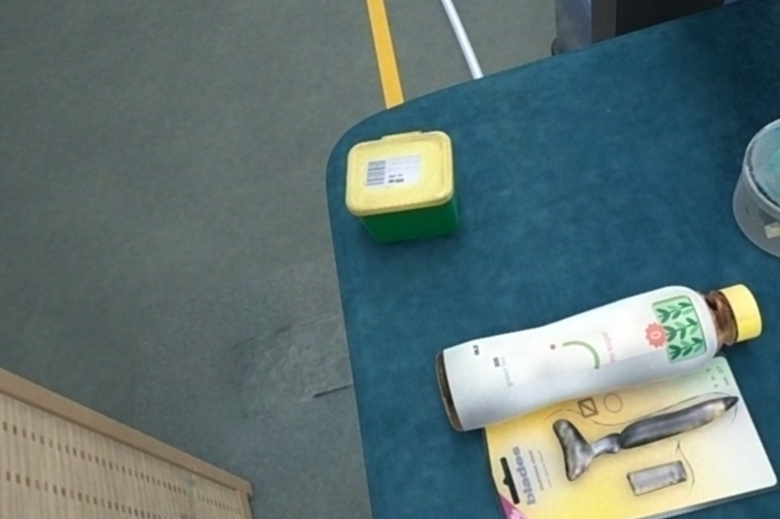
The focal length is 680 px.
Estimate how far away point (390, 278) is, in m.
0.597
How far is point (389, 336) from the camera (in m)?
0.570
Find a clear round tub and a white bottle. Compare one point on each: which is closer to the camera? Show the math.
Clear round tub: at (745, 211), depth ≈ 53.8 cm
White bottle: at (569, 346), depth ≈ 47.4 cm
Comparison: 47.4 < 53.8
Closer to the camera: white bottle
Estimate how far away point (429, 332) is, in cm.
56.5
